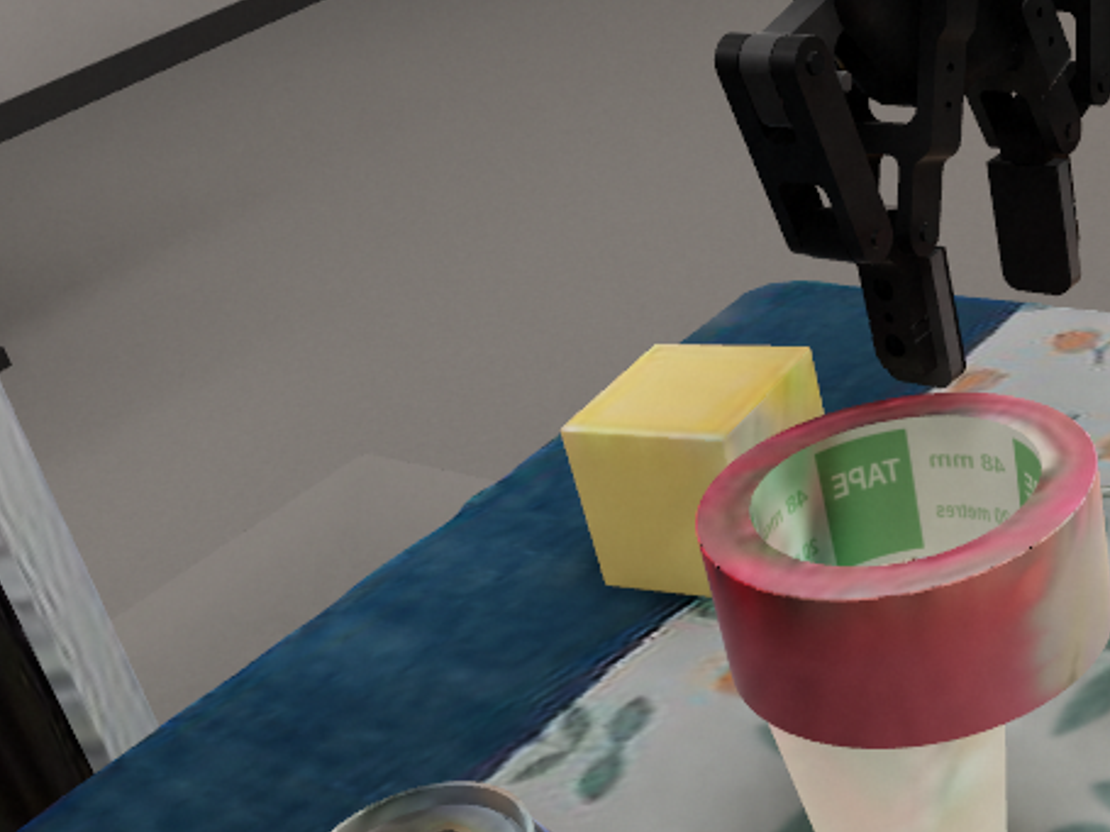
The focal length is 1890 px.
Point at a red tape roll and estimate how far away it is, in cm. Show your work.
Position in the image: (1040, 611)
Endpoints: (715, 610), (1105, 532)
Span in pixels = √((1105 - 715)² + (610 - 532)²) = 398 px
True span ≈ 10.2 cm
Distance = focal length × true span / span in pixels = 1890 × 10.2 / 398 = 48.4 cm
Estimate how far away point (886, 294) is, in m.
0.477
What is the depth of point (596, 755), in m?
0.642
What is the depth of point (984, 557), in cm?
45.8
